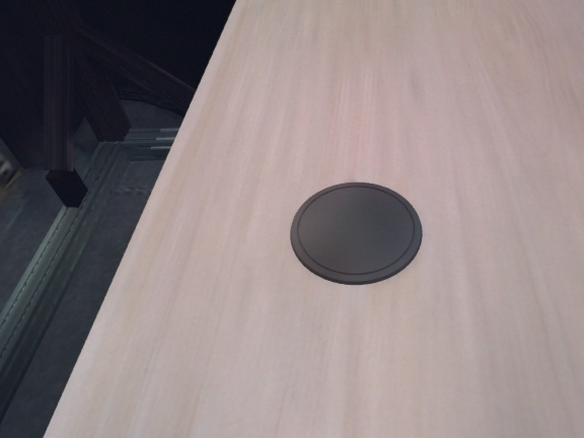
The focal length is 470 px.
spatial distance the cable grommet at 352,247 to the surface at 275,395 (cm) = 5.8
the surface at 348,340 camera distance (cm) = 14.7
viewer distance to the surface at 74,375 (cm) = 15.1
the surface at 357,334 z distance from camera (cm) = 14.8
